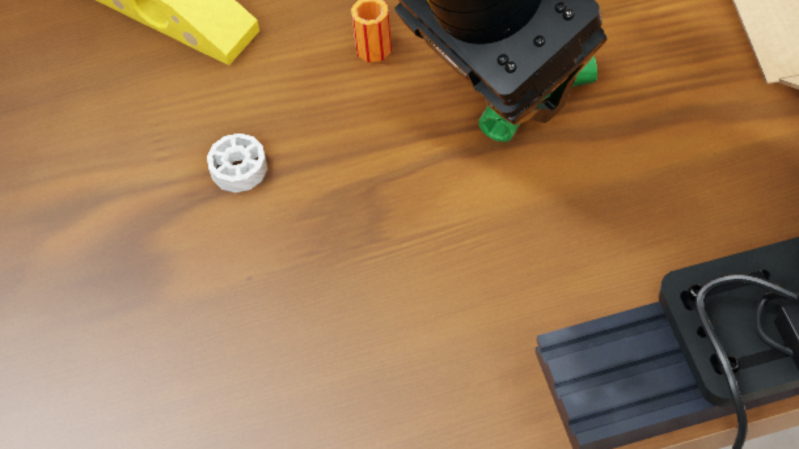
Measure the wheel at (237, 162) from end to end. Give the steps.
Actual size: about 3.3 cm
Edges: (208, 168), (265, 157)
Apparent size = sqrt((265 - 208)^2 + (168 - 157)^2) = 58 px
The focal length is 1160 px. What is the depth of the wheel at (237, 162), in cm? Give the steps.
Distance = focal length * actual size / apparent size = 1160 * 3.3 / 58 = 66.0 cm
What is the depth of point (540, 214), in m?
0.634
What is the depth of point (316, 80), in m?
0.696
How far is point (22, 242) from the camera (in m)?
0.652
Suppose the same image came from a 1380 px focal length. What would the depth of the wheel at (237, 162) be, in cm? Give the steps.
Distance = focal length * actual size / apparent size = 1380 * 3.3 / 58 = 78.5 cm
